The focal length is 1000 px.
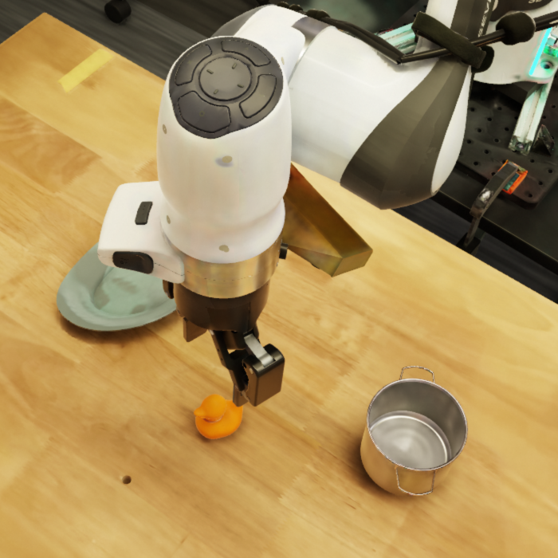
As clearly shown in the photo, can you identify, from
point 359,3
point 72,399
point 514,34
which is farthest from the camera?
point 359,3

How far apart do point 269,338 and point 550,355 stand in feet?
0.989

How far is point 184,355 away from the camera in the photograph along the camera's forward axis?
3.404 ft

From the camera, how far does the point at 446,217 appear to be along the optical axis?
212.3 centimetres

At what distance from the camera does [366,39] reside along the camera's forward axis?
67.1 centimetres

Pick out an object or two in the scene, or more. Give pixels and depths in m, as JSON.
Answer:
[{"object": "orange duck toy", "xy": [217, 418], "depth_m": 0.962}, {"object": "silver metal container", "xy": [398, 441], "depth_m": 0.992}]

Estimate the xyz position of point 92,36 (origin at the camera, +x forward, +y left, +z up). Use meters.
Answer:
(2.380, 0.444, 0.579)

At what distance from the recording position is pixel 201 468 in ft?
3.168

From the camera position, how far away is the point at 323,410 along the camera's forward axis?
1010 mm

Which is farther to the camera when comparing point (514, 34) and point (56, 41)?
point (56, 41)

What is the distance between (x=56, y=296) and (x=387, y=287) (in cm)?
36.2

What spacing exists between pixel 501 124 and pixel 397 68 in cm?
64.4

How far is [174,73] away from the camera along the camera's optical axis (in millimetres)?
600

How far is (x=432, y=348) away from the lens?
3.480ft

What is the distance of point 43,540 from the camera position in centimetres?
91.5

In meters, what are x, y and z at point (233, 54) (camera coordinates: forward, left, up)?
(0.601, 0.028, 0.135)

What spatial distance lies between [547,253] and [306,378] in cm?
33.9
